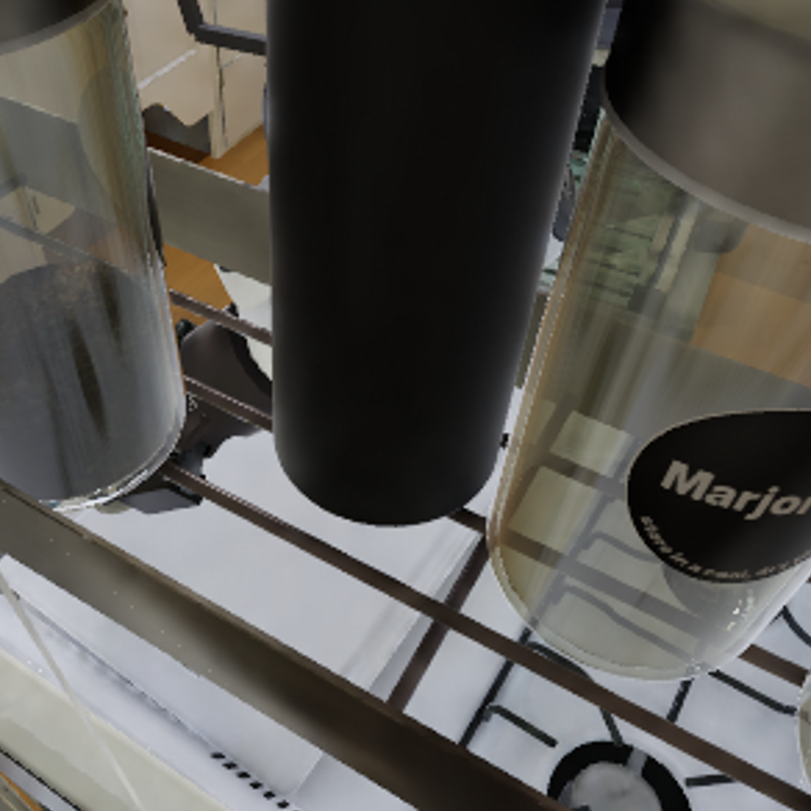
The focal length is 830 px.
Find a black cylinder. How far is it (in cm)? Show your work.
Location: (401, 287)
Edges: (270, 161), (569, 161)
Apparent size = 569 - 270 = 299 px
Physical size ≈ 3.5 cm
Depth = focal length * physical size / apparent size = 830 * 3.5 / 299 = 9.7 cm
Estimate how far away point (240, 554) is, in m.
0.644
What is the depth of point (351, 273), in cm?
10.1
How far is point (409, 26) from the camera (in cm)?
7.8
